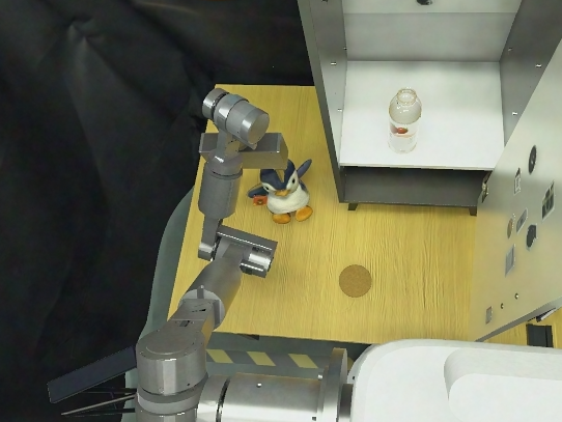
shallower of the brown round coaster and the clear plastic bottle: clear plastic bottle
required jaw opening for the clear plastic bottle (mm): 62
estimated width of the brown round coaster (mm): 88
